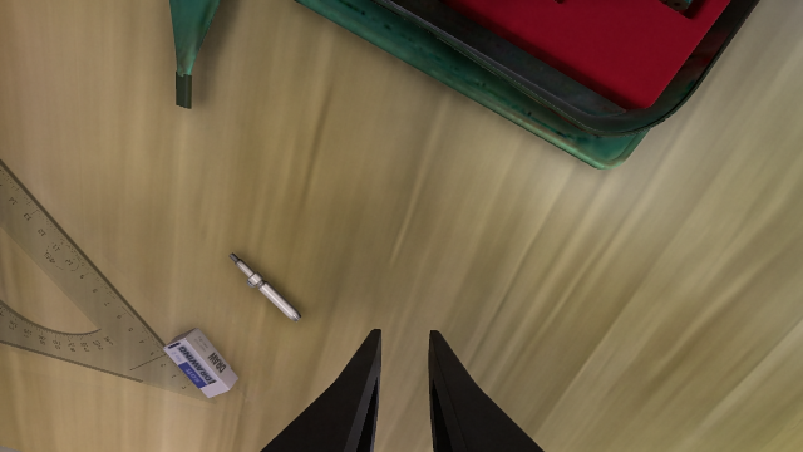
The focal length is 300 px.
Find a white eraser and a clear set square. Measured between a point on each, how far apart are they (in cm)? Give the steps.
White eraser: at (203, 374), depth ≈ 17.8 cm
Clear set square: at (70, 269), depth ≈ 16.9 cm
Difference across the image ≈ 9.6 cm
Depth difference = 17.8 - 16.9 = 0.9 cm
Straight-line distance = √(difference across the image² + depth difference²) = √(9.6² + 0.9²) = 9.6 cm
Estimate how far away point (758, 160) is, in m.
0.128
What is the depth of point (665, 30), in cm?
10.1
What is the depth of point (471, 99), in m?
0.128
